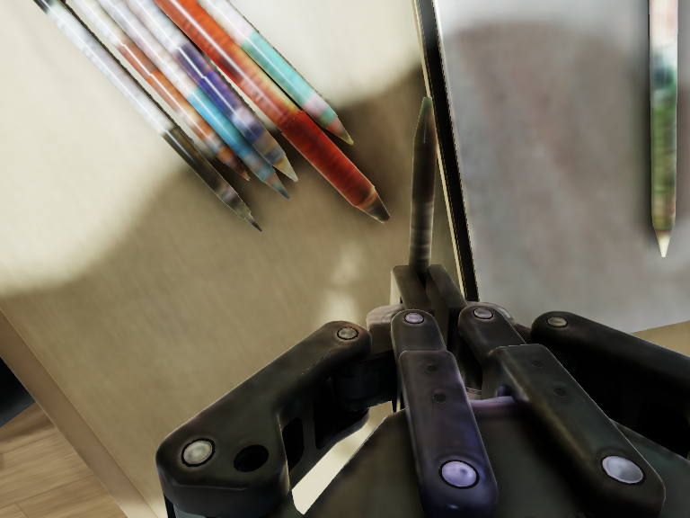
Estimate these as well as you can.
(1) Need the closer of the dark pencil at (421,261) and the black-white pen at (209,175) to the camera.
Solution: the dark pencil
(2) From where this photo was taken, how far away is the red pen at (299,129)? Round it. Write numbers in words.
Solution: twenty centimetres
(3) Find the distance between the spot at pixel (549,148) and the black-white pen at (209,175). Round it. Write numbers in words.
Solution: fifteen centimetres
(4) Straight-line distance, the spot at pixel (142,382) to the teal-white pencil at (233,29)? Round it. Write numbers in words.
Solution: nineteen centimetres
(5) Depth reading at the multicoloured pencil at (659,16)? Round it. Write numbers in words.
Solution: seventeen centimetres
(6) For my depth test, please say which of the teal-white pencil at (233,29) and the spot at pixel (44,256) is the farther object.
Solution: the spot at pixel (44,256)
(7) Where along the depth axis is the spot at pixel (145,138), counting from the camera? Round it. Write numbers in words.
Solution: twenty-one centimetres
(8) Pick the farther one: the blue pencil at (246,153) or the spot at pixel (270,447).
Solution: the blue pencil at (246,153)
